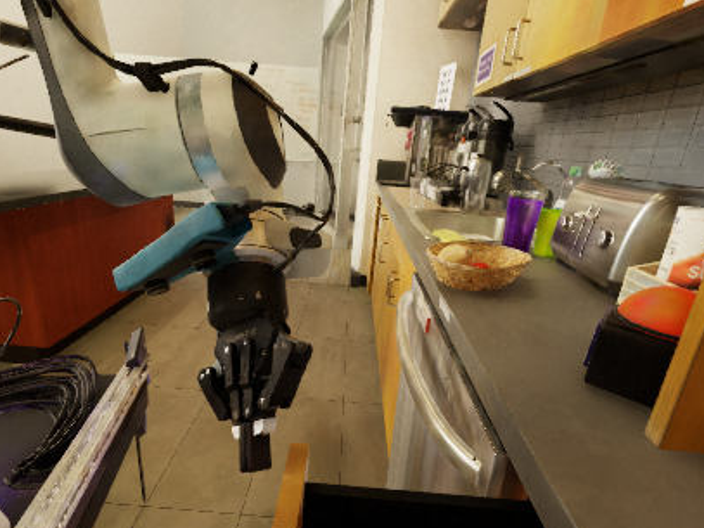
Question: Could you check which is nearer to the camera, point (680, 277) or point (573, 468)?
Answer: Point (573, 468).

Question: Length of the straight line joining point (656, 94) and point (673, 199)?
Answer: 0.590 metres.

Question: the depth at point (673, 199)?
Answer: 0.671 metres.

